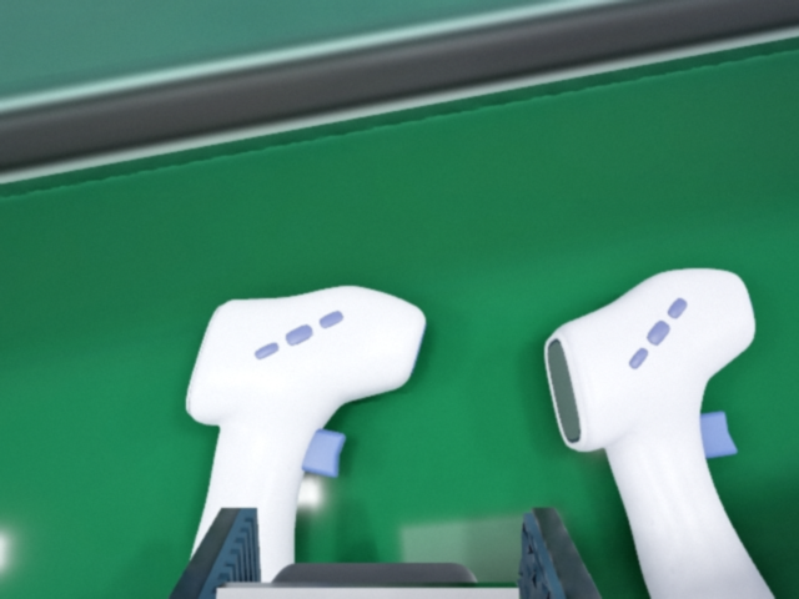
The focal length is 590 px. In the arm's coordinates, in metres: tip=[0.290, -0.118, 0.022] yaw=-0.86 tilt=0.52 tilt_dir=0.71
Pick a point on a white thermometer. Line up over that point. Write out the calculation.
White thermometer: at (272, 346)
Going straight down, the gripper lands at: (392, 526)
Error right in the image ≈ -0.046 m
Error up in the image ≈ 0.067 m
Image right, in the arm's axes = (cos(yaw), sin(yaw)) = (cos(-0.86), sin(-0.86)) = (0.652, -0.758)
Image up, in the arm's axes = (-sin(yaw), cos(yaw)) = (0.758, 0.652)
Move = error right · image right + error up · image up = -0.046 · (0.652, -0.758) + 0.067 · (0.758, 0.652) = (0.021, 0.079) m
Goal = tip + move = (0.290, -0.118) + (0.021, 0.079) = (0.311, -0.039) m
Distance to move = √(0.021² + 0.079²) = 0.082 m
Lined up before the move (within 0.02 m)? 0.082 ≥ 0.02, so no
